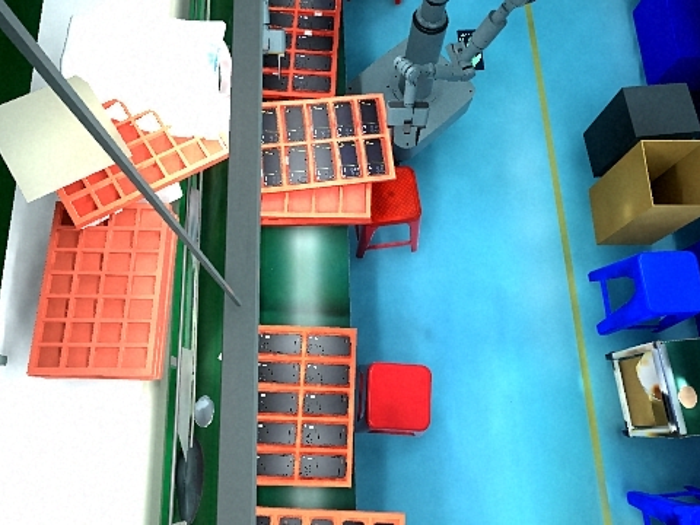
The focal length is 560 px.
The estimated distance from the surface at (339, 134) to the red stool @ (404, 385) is 3.6 ft.
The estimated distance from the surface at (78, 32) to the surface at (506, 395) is 7.9 ft.
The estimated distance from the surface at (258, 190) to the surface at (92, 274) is 2.6 ft.
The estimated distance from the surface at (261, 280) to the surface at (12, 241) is 2.7 ft.
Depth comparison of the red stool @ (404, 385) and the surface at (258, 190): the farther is the red stool @ (404, 385).
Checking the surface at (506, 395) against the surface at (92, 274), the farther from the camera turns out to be the surface at (506, 395).
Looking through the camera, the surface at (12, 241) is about 5.8 ft away.
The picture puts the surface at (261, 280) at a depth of 7.2 ft.
